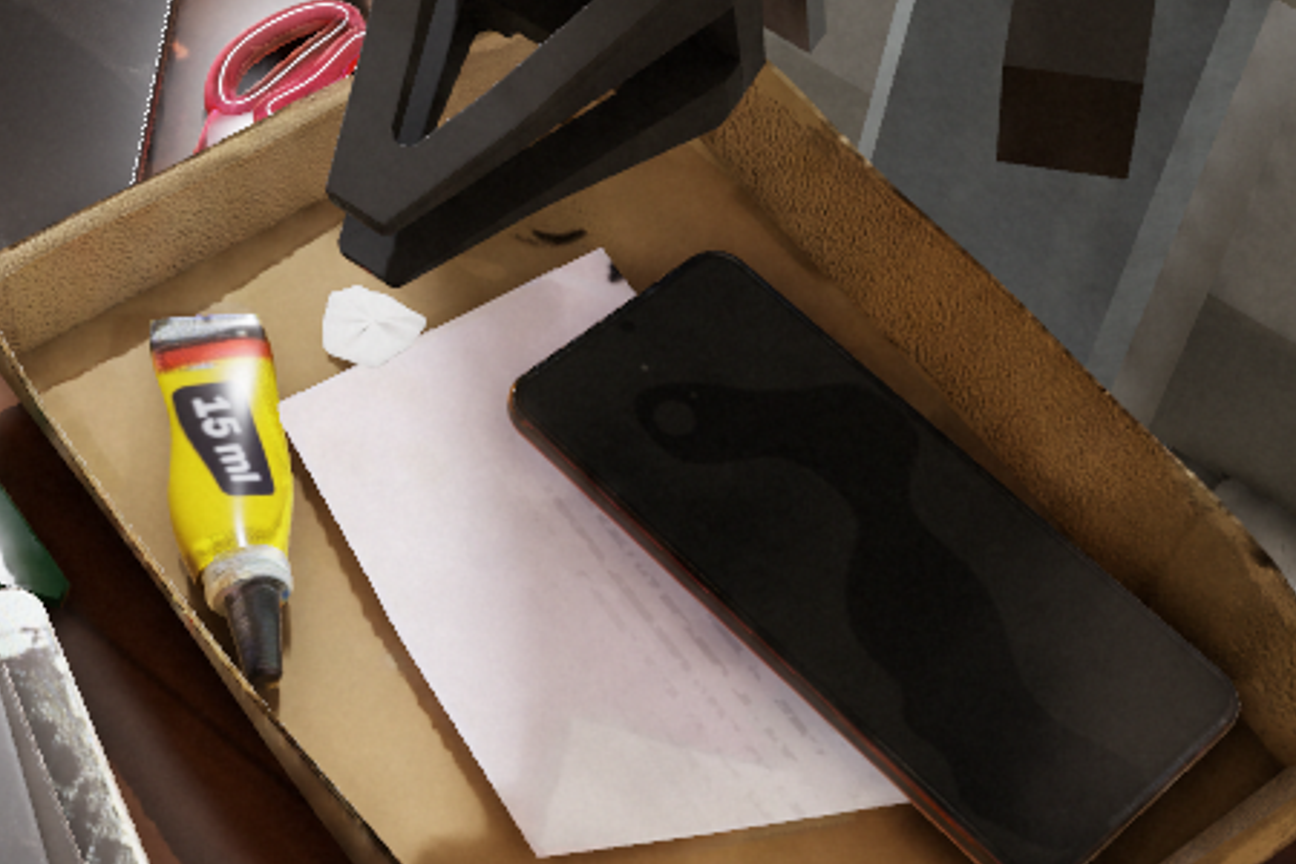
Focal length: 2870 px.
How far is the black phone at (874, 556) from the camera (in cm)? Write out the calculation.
Real size ≈ 16.4 cm
Endpoints: (612, 311), (1143, 808)
Size in pixels = √((1143 - 612)² + (808 - 311)²) = 727 px
Distance from the camera = focal length · real size / size in pixels = 2870 · 16.4 / 727 = 64.7 cm
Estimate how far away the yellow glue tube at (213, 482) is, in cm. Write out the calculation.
Real size ≈ 2.8 cm
Endpoints: (167, 488), (290, 474)
Size in pixels = √((290 - 167)² + (488 - 474)²) = 124 px
Distance from the camera = focal length · real size / size in pixels = 2870 · 2.8 / 124 = 64.8 cm
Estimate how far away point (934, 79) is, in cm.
102.1
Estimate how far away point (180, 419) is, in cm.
65.7
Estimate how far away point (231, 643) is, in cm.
62.7
